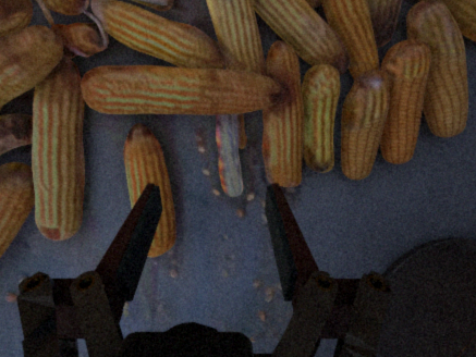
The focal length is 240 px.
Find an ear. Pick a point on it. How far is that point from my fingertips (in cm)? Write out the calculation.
Where the fingertips would meet: pixel (213, 191), depth ≈ 15.9 cm
Ear: pixel (438, 20), depth ≈ 28.4 cm
Ahead = object depth − fingertip depth = 28.4 − 15.9 = 12.5 cm
Right of the fingertips ≈ 25.7 cm
Down from the fingertips ≈ -17.9 cm
Straight-line distance = √(ahead² + right² + down²) = √(12.5² + 25.7² + (-17.9)²) = 33.7 cm
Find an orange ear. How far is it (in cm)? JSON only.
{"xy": [350, 23], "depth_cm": 28.4}
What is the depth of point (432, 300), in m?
0.262
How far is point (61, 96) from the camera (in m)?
0.256
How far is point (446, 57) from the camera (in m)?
0.286
